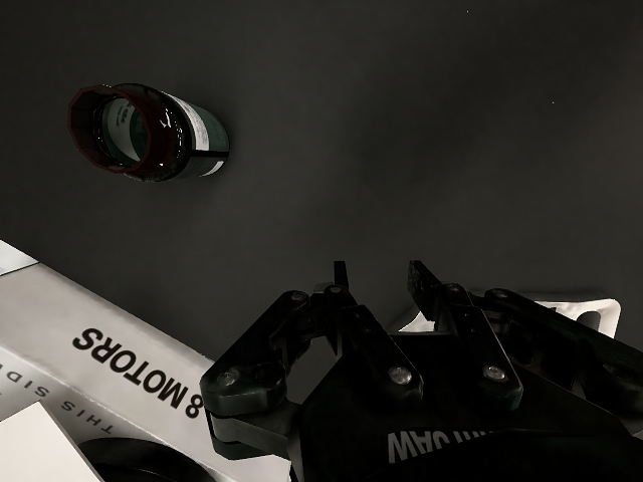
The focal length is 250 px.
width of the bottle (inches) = 2.4
